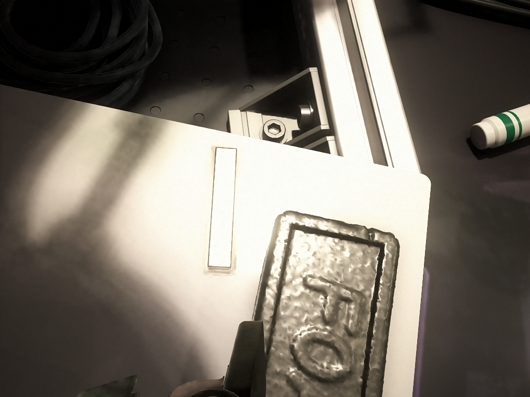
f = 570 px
side offset from the gripper to the marker = 8.3 cm to the right
the grey cable coil near (71, 85) horizontal offset from tool tip = 16.1 cm to the left
TCP lateral offset to the spot at pixel (490, 26) = 9.1 cm to the right
